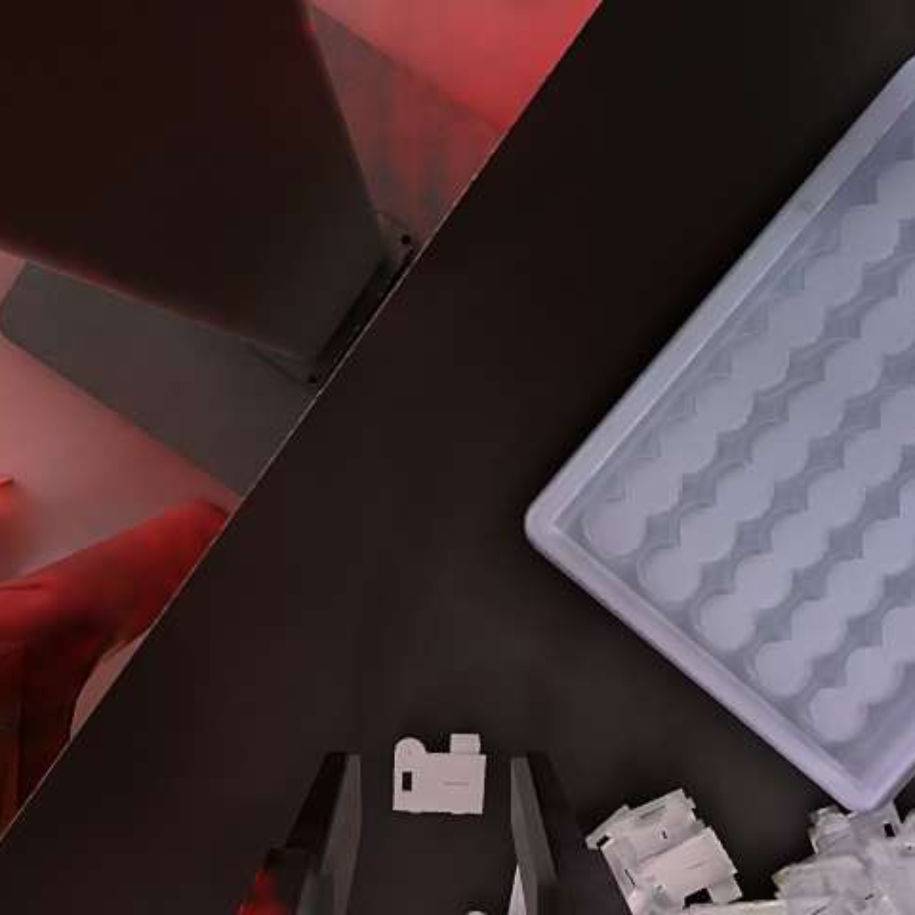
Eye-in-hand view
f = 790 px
Input: In the image from the wrist camera, what shift lines the gripper up on the white tray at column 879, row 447?
Output: Slide 9.2 cm right and 6.9 cm up.
Input: How deep is the flat plastic plate at column 443, row 772 relative to the fingertips, in the gripper's pointing direction?
Output: Roughly 1.2 cm.
Input: If I wanted my jaws lined up with the spot at column 2, row 143, how far would I slide sideways?
Output: 12.2 cm left, approximately.
Input: Determine the left-right offset of the spot at column 786, row 180 from the fingertips.
Output: Probably 7.5 cm right.
